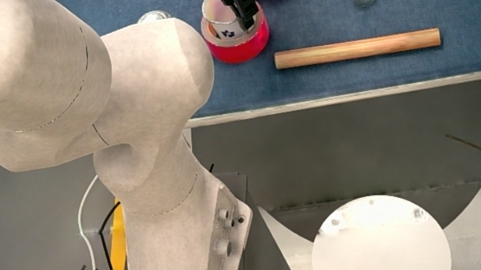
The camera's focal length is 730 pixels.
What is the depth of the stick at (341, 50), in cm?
103.6
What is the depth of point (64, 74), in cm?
52.3
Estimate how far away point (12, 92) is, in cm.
48.5
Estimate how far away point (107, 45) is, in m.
0.717
